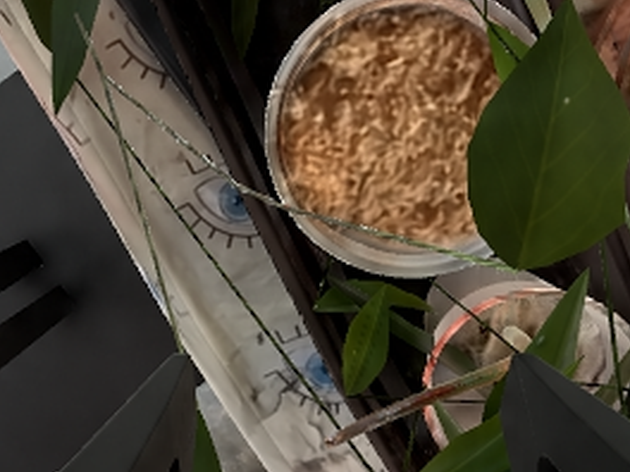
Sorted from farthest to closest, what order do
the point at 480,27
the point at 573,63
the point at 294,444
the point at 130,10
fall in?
the point at 294,444, the point at 130,10, the point at 480,27, the point at 573,63

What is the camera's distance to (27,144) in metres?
0.964

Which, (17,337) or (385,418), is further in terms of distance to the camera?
(17,337)

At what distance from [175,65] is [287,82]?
0.586 ft

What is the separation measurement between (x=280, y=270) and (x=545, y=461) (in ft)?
0.665

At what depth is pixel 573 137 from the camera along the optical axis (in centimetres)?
11.2

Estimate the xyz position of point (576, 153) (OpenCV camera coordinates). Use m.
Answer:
(0.048, -0.016, 0.112)

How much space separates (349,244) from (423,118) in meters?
0.059

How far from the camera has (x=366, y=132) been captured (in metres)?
0.233

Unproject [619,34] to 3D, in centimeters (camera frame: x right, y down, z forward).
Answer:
(14.9, -9.9, 29.3)

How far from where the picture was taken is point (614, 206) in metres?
0.112

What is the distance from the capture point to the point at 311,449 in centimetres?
44.4

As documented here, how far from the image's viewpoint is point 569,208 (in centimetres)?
11.4

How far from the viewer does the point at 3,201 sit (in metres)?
0.988

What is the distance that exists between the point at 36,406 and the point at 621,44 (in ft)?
3.568

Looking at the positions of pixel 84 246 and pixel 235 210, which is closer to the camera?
pixel 235 210

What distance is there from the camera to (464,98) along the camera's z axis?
0.237m
